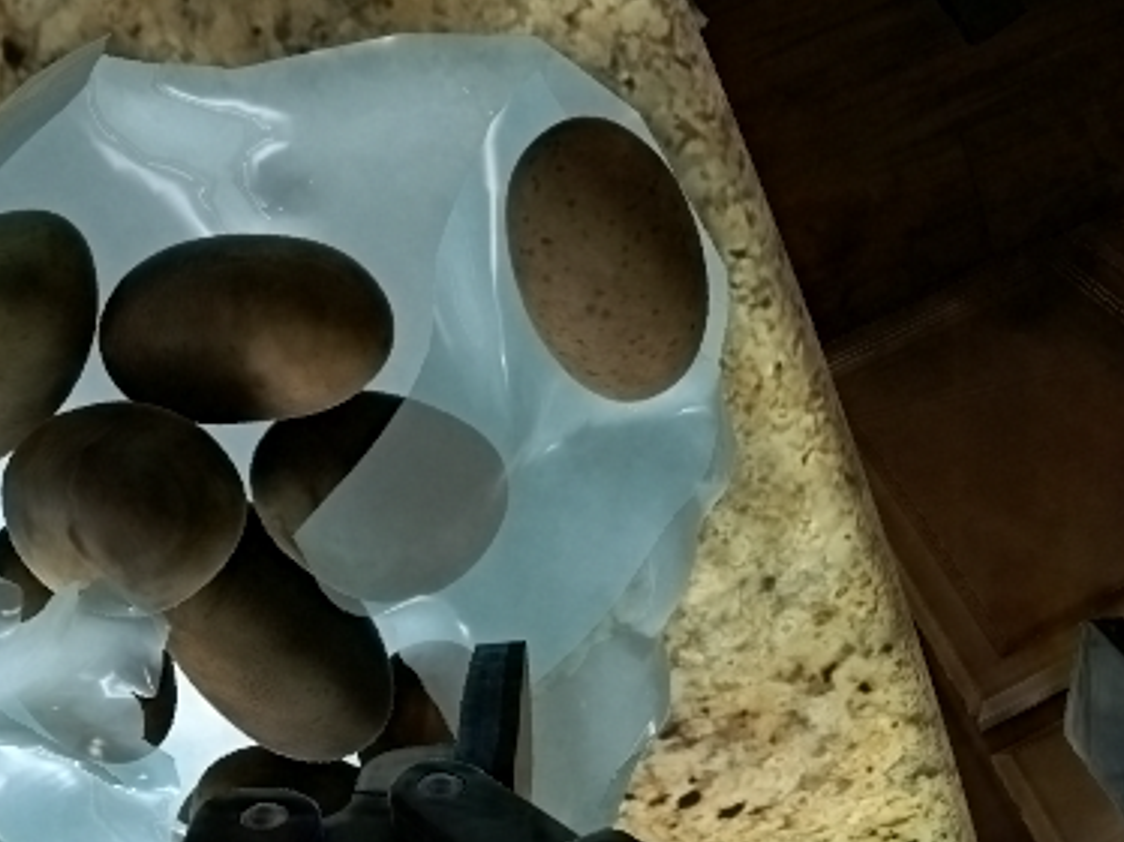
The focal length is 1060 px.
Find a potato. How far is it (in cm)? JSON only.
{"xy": [644, 269], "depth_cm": 23.4}
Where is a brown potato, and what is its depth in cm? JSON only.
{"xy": [115, 515], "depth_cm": 20.8}
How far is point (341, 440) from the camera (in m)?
0.248
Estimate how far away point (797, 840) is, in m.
0.428
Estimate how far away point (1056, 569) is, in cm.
83.6
